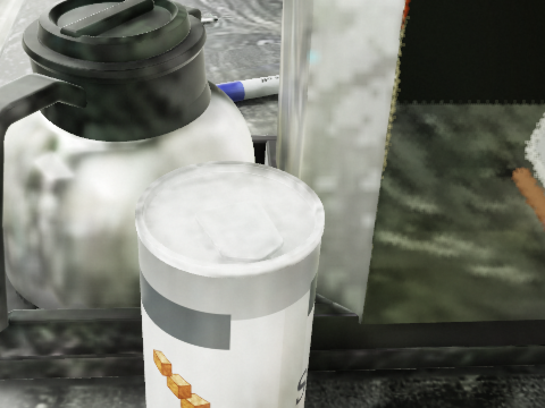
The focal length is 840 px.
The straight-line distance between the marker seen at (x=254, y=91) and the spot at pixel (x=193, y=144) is 12.9 inches.
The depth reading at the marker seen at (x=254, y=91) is 31.7 inches.
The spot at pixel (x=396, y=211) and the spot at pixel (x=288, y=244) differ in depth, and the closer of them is the spot at pixel (x=288, y=244).
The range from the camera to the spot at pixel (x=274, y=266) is 12.6 inches.
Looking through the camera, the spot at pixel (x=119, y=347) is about 19.5 inches away.
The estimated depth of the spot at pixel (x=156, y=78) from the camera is 18.3 inches.
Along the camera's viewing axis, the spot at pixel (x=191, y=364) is 13.6 inches out.
